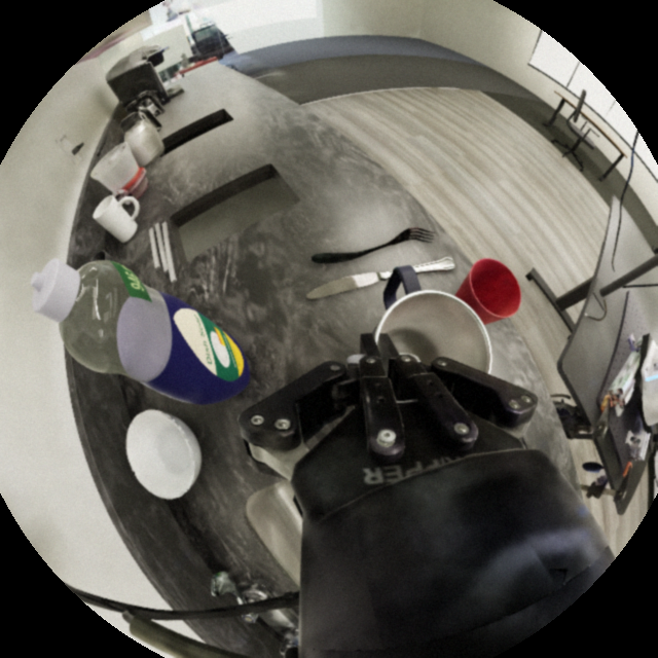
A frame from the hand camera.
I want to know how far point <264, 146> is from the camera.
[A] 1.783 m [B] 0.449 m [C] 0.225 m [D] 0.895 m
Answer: [B]
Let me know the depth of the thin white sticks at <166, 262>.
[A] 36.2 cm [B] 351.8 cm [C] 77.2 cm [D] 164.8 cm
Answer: [A]
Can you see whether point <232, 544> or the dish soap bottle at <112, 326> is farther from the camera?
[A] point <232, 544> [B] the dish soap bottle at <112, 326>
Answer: [A]
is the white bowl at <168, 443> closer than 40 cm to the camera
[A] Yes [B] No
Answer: [A]
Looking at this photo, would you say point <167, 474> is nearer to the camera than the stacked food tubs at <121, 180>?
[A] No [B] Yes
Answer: [B]
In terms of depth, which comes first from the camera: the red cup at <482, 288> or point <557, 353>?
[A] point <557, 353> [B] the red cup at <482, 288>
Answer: [B]
